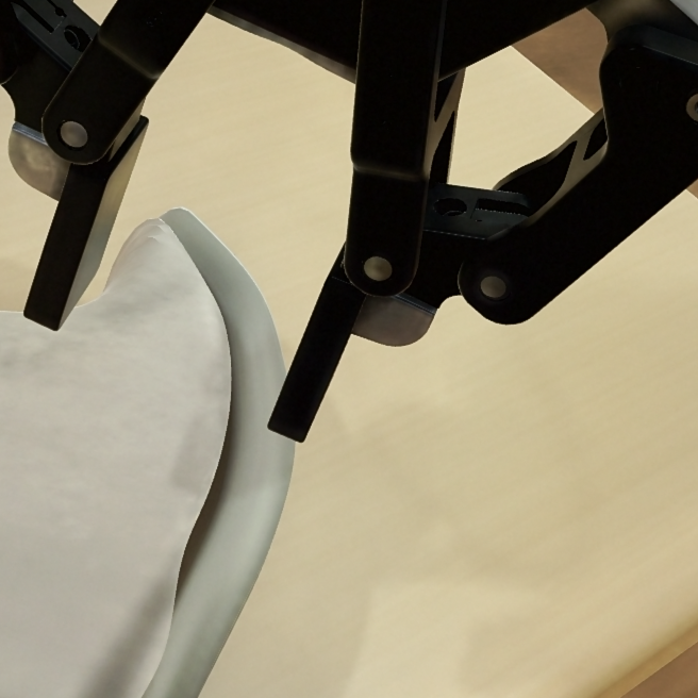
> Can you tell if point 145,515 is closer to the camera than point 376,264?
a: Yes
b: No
b
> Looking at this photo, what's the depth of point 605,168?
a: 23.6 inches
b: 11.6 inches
b
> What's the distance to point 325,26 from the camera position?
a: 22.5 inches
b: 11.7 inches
b
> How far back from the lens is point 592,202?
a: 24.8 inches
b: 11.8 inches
b
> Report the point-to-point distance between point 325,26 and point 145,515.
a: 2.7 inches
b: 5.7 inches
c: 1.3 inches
b
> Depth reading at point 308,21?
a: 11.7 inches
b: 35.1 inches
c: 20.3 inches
a
